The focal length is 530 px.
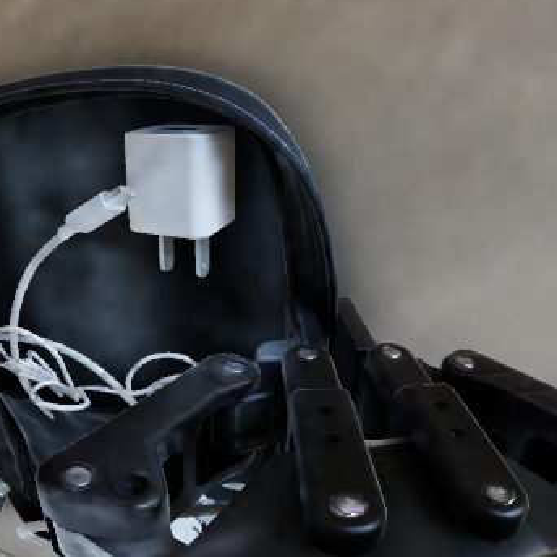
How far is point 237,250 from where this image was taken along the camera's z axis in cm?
17.7

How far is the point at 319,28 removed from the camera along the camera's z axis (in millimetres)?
150

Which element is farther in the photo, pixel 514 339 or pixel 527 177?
pixel 514 339

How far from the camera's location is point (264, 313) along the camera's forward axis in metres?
0.181

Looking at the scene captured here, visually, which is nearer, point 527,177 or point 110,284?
point 527,177

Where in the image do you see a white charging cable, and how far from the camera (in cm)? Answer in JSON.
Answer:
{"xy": [117, 201], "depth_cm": 14.5}

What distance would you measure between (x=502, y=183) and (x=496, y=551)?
0.121 m

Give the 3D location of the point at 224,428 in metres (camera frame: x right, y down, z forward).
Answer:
(-0.012, 0.035, 0.120)

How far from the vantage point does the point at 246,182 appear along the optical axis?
0.545ft

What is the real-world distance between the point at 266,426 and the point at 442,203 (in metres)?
0.092

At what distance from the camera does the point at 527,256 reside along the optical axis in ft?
0.552

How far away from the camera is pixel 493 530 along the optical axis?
72mm

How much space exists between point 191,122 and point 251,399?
9.0 centimetres

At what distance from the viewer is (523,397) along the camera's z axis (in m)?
0.112

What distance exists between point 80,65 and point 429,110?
116 millimetres

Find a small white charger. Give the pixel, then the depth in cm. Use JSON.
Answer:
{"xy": [167, 182], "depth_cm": 14.1}

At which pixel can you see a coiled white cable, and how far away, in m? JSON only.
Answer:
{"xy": [34, 374], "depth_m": 0.172}

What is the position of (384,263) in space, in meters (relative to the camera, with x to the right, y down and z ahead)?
(0.036, -0.005, 0.176)

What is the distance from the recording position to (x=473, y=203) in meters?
0.164
